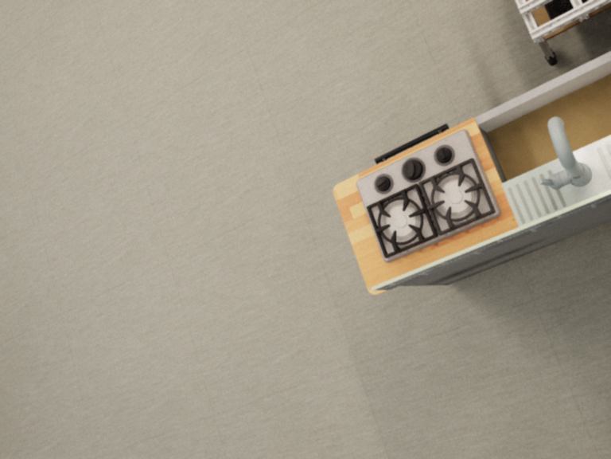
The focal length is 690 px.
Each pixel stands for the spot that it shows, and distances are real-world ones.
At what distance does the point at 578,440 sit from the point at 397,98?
1.159 meters

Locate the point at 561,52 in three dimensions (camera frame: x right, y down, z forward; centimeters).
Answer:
(74.7, -51.5, 202.5)

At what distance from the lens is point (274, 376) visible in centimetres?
239.9

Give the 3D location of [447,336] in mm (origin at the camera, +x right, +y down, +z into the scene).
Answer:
(436, 328, 2127)

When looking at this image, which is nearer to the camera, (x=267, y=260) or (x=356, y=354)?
(x=356, y=354)

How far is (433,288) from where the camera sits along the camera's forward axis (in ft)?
7.074

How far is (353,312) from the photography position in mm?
2276

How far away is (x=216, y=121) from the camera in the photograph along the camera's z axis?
258.2 centimetres

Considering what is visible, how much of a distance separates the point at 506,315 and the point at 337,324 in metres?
0.551

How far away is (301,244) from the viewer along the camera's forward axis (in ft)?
7.815

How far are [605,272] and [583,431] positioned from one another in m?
0.445

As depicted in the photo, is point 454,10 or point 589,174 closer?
point 589,174

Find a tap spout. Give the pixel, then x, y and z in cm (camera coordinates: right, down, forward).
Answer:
(564,150), at (47.8, -14.6, 128.0)

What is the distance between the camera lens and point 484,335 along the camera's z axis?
81.71 inches

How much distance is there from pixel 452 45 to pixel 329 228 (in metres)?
0.707

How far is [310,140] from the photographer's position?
239.2cm

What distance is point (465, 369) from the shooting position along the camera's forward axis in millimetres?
2095
